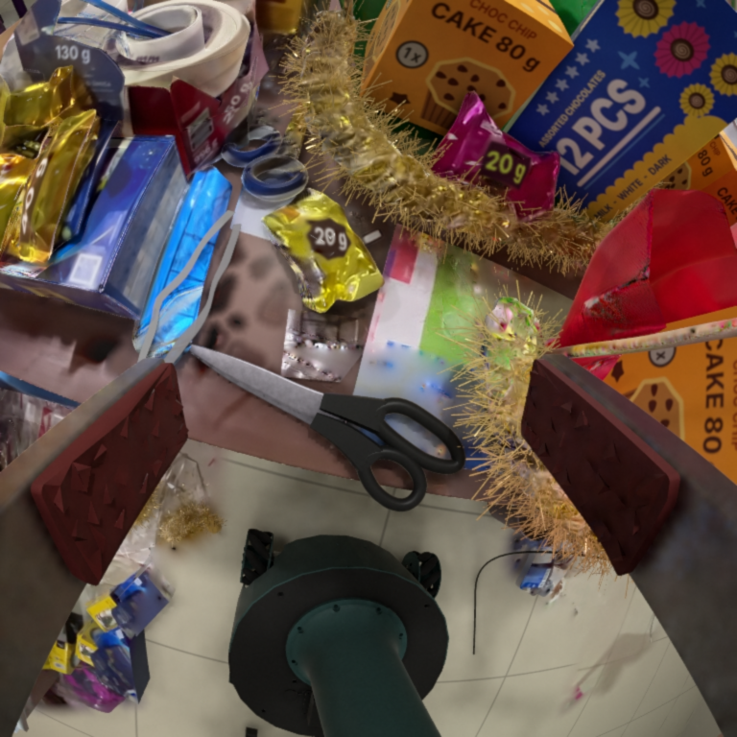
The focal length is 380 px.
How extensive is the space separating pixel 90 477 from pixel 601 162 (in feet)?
0.899

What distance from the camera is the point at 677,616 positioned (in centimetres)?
2.7

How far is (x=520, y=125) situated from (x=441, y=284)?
0.122m

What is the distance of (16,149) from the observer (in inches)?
4.64

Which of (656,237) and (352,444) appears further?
(352,444)

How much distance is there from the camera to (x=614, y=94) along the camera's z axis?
0.141m

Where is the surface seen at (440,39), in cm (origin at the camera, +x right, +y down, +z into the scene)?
(3.8, -17.1, 14.4)

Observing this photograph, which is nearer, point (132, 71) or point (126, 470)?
point (126, 470)

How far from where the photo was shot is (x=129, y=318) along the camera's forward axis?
8.05 inches

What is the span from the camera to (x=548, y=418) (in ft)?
0.201

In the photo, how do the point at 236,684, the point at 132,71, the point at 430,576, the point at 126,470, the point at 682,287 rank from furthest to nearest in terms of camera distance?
1. the point at 430,576
2. the point at 236,684
3. the point at 682,287
4. the point at 132,71
5. the point at 126,470

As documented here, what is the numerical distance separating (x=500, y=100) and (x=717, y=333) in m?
0.177

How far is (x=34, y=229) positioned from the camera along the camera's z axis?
126 mm

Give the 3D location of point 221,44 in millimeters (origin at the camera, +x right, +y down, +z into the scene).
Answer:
(-103, -227, 184)

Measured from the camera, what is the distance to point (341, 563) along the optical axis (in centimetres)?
67.1

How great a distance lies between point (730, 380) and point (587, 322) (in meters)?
0.076

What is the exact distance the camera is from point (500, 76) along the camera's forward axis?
0.159m
